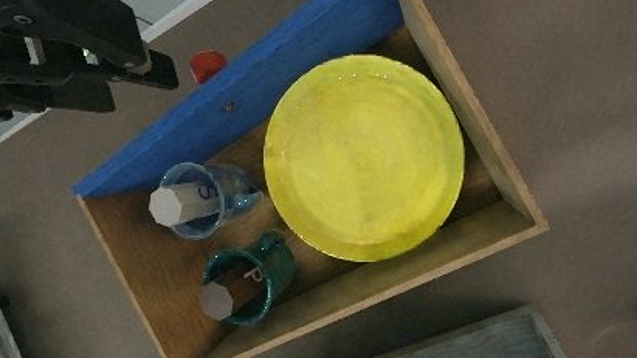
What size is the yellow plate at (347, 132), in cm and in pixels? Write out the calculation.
Real span ≈ 18.6 cm
Edges: (291, 85), (436, 230)
Span in pixels = √((436 − 291)² + (230 − 85)²) = 205 px
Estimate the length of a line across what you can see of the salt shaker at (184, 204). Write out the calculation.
Real span ≈ 3.6 cm
Edges: (179, 184), (188, 221)
Span in pixels = √((188 − 179)² + (221 − 184)²) = 38 px
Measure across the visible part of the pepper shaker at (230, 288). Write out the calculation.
Real span ≈ 3.4 cm
Edges: (222, 274), (241, 305)
Span in pixels = √((241 − 222)² + (305 − 274)²) = 36 px
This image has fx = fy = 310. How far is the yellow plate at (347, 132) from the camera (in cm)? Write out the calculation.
Distance from the camera = focal length × real span ÷ span in pixels = 310 × 18.6 ÷ 205 = 28.1 cm
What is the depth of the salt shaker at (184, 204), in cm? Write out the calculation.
Distance from the camera = focal length × real span ÷ span in pixels = 310 × 3.6 ÷ 38 = 29.4 cm
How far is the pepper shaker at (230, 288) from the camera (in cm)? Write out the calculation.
Distance from the camera = focal length × real span ÷ span in pixels = 310 × 3.4 ÷ 36 = 29.3 cm
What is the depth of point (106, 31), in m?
0.13
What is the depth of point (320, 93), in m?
0.29
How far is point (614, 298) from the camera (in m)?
0.29
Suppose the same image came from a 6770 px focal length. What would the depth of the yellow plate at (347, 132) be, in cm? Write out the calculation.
Distance from the camera = focal length × real span ÷ span in pixels = 6770 × 18.6 ÷ 205 = 614.3 cm
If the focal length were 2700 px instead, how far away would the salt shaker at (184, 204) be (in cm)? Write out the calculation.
Distance from the camera = focal length × real span ÷ span in pixels = 2700 × 3.6 ÷ 38 = 255.8 cm
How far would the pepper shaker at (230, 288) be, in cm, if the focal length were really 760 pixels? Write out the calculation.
Distance from the camera = focal length × real span ÷ span in pixels = 760 × 3.4 ÷ 36 = 71.8 cm
